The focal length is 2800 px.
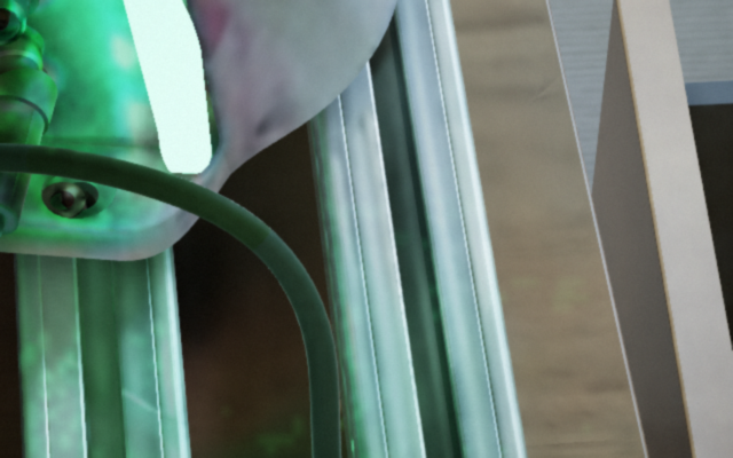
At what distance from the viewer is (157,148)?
2.133 ft

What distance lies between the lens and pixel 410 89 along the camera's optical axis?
2.295 feet

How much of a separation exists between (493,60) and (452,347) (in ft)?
0.42

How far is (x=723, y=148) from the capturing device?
1.12 meters

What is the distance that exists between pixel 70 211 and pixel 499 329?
0.340 feet

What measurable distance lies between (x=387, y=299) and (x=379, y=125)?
6.4 cm

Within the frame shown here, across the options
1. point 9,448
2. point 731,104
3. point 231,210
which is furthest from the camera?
point 731,104

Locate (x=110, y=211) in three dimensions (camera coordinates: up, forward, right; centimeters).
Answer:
(0.4, 64.0, -5.9)

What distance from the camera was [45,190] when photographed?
646 mm

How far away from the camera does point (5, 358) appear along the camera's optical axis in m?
0.69

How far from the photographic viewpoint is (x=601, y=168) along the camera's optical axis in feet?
3.84

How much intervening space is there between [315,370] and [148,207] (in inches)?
3.75

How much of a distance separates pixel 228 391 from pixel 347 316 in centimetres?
4.8

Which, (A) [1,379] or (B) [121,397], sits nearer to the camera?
(B) [121,397]

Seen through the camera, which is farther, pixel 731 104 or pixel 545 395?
pixel 731 104

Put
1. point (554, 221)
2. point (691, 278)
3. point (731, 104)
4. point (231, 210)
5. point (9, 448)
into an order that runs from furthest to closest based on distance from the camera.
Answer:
point (731, 104) > point (691, 278) > point (554, 221) > point (9, 448) > point (231, 210)

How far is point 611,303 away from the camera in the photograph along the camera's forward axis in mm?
707

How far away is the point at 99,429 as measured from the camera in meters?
0.65

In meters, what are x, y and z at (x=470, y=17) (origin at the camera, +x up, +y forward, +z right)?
(0.058, 0.766, 0.028)

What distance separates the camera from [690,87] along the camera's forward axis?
1108 millimetres

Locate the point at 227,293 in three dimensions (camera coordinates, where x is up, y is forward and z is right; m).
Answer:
(-0.016, 0.707, -0.035)

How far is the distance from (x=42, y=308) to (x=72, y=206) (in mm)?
29

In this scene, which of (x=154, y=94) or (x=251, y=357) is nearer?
(x=154, y=94)
